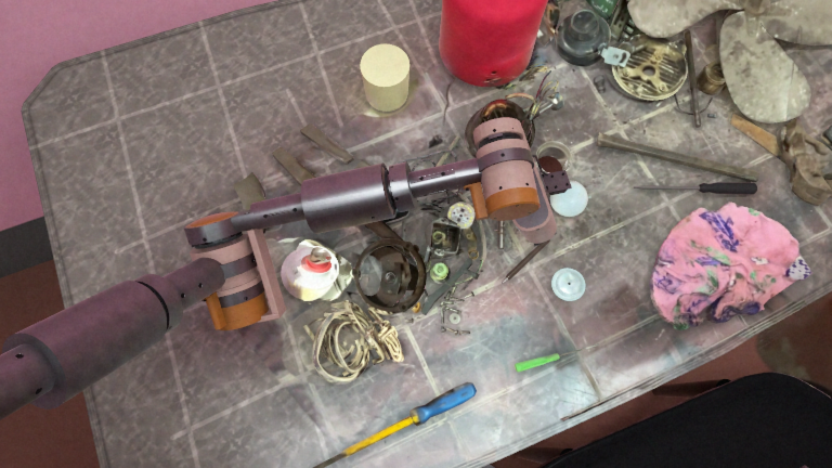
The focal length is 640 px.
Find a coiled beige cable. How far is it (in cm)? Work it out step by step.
Location: (356, 316)
Opposite edges: (313, 361), (375, 320)
Apparent size = √((375 - 313)² + (361 - 320)²) = 74 px
Actual size ≈ 10.2 cm
Distance = focal length × actual size / apparent size = 640 × 10.2 / 74 = 88.2 cm
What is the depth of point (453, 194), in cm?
97.6
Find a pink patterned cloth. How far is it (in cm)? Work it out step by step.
Location: (687, 269)
Opposite edges: (658, 311), (779, 223)
Apparent size = √((779 - 658)² + (311 - 223)²) = 150 px
Actual size ≈ 23.3 cm
Distance = focal length × actual size / apparent size = 640 × 23.3 / 150 = 99.4 cm
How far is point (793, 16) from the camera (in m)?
1.06
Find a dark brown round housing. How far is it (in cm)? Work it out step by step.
Location: (388, 300)
Opposite edges: (377, 240), (403, 313)
Apparent size = √((403 - 377)² + (313 - 240)²) = 77 px
Actual size ≈ 11.3 cm
Distance = focal length × actual size / apparent size = 640 × 11.3 / 77 = 93.9 cm
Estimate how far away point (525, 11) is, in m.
0.89
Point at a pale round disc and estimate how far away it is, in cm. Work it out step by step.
Location: (571, 289)
Opposite edges: (551, 284), (584, 284)
Apparent size = 584 - 551 = 33 px
Actual size ≈ 4.9 cm
Distance = focal length × actual size / apparent size = 640 × 4.9 / 33 = 95.0 cm
